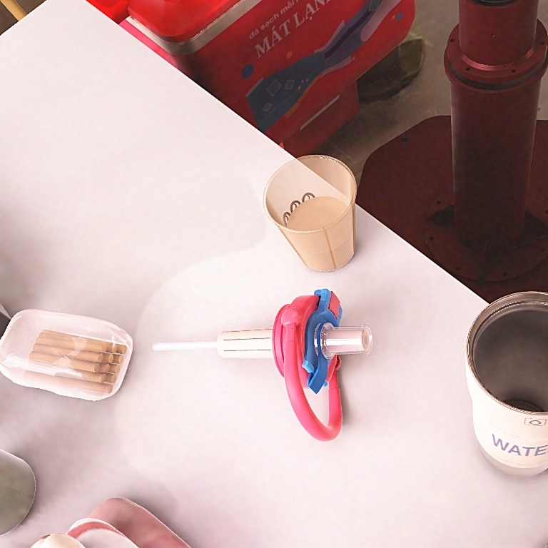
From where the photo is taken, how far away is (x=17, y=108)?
1000 mm

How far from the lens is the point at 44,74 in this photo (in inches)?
40.22

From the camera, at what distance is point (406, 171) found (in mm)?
1517

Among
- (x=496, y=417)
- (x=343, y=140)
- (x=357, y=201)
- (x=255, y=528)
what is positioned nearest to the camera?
(x=496, y=417)

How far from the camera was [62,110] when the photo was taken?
0.98 metres

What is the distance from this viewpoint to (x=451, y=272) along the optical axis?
4.503 feet

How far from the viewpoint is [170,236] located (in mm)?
825

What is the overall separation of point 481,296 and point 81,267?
80.1 cm

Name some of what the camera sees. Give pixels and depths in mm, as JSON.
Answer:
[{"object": "clear cylinder", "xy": [362, 340], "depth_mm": 627}, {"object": "cup", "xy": [321, 226], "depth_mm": 726}]

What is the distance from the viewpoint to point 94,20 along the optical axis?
3.460 ft

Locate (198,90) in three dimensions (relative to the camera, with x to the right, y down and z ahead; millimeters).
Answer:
(-99, -242, 931)

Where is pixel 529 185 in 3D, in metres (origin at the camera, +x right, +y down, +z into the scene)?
(0.514, -0.179, 1.418)

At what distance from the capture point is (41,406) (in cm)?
75.7

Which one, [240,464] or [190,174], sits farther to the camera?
[190,174]

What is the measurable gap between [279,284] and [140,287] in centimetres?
16.3

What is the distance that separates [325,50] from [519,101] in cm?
53.5

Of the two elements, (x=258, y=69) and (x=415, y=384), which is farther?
(x=258, y=69)

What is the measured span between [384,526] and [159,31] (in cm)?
90.4
